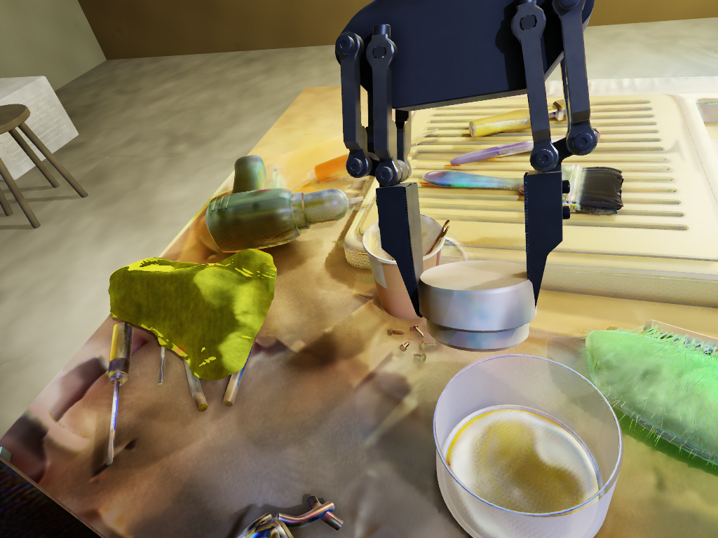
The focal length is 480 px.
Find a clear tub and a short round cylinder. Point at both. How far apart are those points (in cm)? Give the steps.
Clear tub: at (536, 449), depth ≈ 35.2 cm
Short round cylinder: at (468, 291), depth ≈ 18.5 cm
Difference across the image ≈ 15.3 cm
Depth difference = 35.2 - 18.5 = 16.7 cm
Straight-line distance = √(difference across the image² + depth difference²) = √(15.3² + 16.7²) = 22.6 cm
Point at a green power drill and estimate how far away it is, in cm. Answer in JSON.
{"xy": [249, 220], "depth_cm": 54.0}
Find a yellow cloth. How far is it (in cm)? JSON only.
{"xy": [218, 342], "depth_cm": 43.2}
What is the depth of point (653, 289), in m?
0.43
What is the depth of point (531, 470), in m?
0.34
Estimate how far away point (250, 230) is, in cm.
54.7
